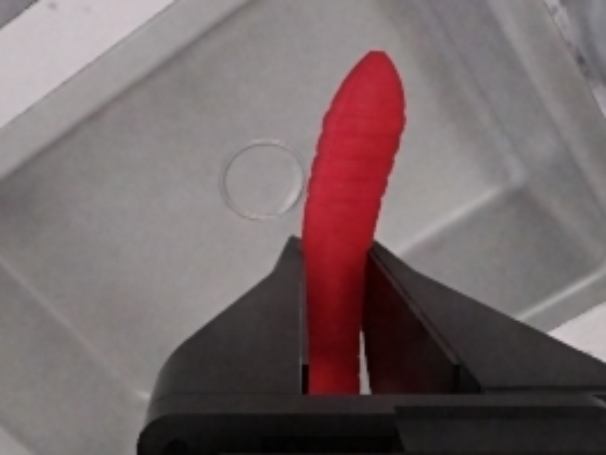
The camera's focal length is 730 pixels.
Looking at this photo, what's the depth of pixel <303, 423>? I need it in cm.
The depth is 9 cm.
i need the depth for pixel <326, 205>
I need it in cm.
Depth: 15 cm.
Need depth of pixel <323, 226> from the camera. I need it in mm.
It's 156 mm away.
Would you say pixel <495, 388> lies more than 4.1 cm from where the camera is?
yes
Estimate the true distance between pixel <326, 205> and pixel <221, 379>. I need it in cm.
6 cm
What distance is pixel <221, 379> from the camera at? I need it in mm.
Approximately 98 mm.
